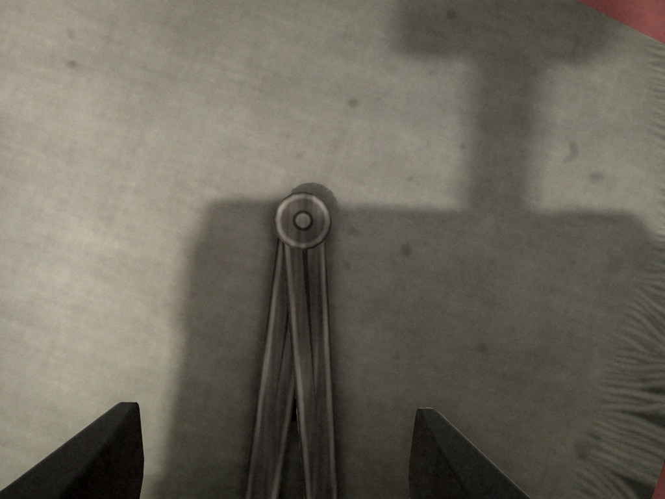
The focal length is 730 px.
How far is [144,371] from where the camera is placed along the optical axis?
0.498 feet

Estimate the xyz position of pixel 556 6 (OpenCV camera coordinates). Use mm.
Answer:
(50, -54, 161)

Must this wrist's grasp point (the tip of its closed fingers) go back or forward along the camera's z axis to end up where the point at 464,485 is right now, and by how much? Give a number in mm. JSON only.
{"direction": "back", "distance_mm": 32}

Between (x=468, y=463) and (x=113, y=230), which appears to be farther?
(x=113, y=230)

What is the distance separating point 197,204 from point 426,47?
0.199 feet

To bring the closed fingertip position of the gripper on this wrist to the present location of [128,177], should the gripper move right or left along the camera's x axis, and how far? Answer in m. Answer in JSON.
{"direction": "left", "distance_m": 0.035}

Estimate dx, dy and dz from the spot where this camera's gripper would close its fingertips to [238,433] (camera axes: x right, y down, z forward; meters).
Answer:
(-0.011, 0.009, 0.036)

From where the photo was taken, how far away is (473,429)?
15.4 cm

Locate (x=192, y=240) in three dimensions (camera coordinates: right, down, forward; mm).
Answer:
(-30, -2, 154)

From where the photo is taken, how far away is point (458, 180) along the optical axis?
0.16 m

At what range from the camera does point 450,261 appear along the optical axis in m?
0.16

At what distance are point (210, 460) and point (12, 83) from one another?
90mm

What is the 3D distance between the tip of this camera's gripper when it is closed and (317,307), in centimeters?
3.7

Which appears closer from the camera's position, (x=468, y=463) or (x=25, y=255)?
(x=468, y=463)

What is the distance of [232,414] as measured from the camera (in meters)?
0.15

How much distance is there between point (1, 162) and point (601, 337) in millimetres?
133

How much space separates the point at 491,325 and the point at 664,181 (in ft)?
0.16

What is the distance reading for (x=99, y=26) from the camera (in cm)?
15.6

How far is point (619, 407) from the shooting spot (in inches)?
6.16

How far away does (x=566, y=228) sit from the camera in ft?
0.52

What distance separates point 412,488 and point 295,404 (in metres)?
0.04

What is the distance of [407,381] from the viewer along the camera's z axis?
15.4cm

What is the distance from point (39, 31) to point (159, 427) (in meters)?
0.09

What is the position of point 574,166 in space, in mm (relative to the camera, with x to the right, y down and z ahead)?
(53, -18, 159)
